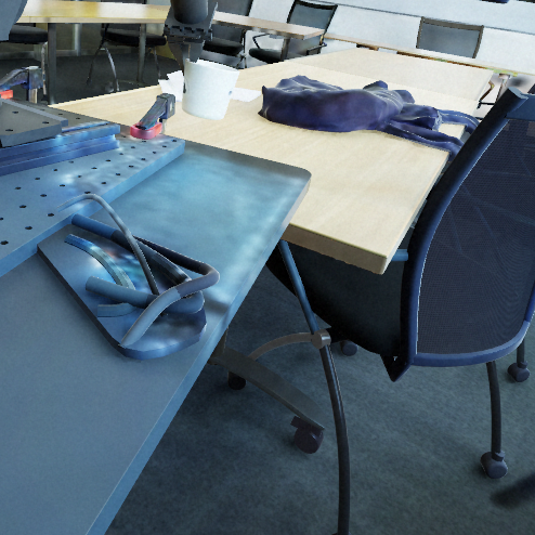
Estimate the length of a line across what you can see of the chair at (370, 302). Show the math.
Real size ~ 48.5 cm
Opposite edges: (280, 282), (523, 337)
Size in pixels = sqrt((523 - 280)**2 + (337 - 282)**2) = 249 px
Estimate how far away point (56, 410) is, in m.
0.248
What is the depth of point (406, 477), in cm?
124.6
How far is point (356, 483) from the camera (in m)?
1.213
